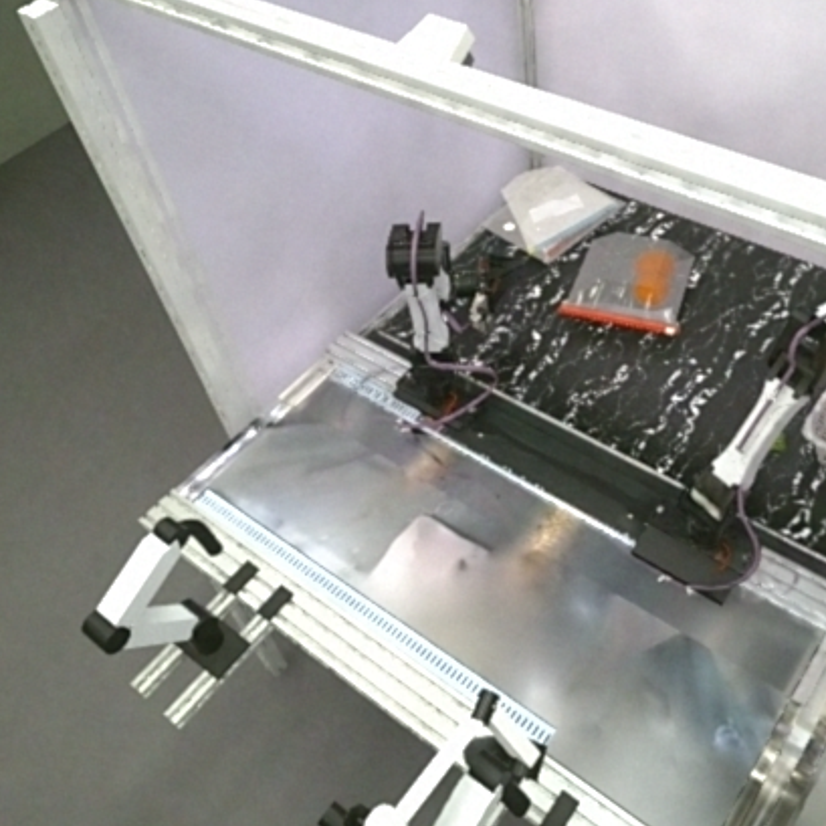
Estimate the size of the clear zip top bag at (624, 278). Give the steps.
Actual span ≈ 24.4 cm
Edge pixels: (579, 269), (684, 290)
Span in pixels = √((684 - 579)² + (290 - 269)²) = 107 px
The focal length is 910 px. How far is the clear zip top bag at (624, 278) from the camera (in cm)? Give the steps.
Depth = focal length × actual span / span in pixels = 910 × 24.4 / 107 = 207.5 cm
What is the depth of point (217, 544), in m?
1.472
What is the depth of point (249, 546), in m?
1.716
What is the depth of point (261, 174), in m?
1.684
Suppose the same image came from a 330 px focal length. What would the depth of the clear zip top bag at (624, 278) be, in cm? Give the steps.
Depth = focal length × actual span / span in pixels = 330 × 24.4 / 107 = 75.3 cm
